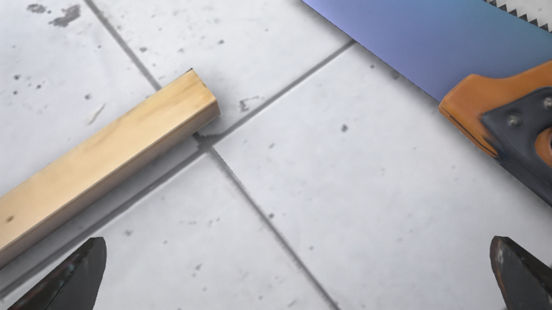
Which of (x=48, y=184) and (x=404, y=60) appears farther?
(x=404, y=60)

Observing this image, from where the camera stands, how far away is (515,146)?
1.135 ft

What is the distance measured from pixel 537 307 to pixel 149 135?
279 millimetres

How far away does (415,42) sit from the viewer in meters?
0.386

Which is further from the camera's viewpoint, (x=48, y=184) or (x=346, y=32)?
(x=346, y=32)

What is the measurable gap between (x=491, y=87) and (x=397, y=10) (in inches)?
3.39

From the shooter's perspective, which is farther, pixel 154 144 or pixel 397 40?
pixel 397 40

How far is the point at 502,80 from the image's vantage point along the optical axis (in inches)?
14.42

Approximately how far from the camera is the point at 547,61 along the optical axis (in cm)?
37.2

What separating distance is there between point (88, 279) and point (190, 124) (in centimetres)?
25.4

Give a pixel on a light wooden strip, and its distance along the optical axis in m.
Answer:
(118,151), 0.341 m

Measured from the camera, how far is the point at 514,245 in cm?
11.1

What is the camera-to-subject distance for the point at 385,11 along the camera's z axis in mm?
395

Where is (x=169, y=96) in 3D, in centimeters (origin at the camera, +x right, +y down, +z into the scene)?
(-6.8, -3.7, 35.2)

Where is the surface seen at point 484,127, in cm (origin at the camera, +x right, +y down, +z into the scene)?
(13.3, -1.8, 35.5)

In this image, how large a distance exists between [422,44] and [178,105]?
173 mm

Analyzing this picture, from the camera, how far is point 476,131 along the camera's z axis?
1.167ft

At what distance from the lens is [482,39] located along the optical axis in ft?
1.269
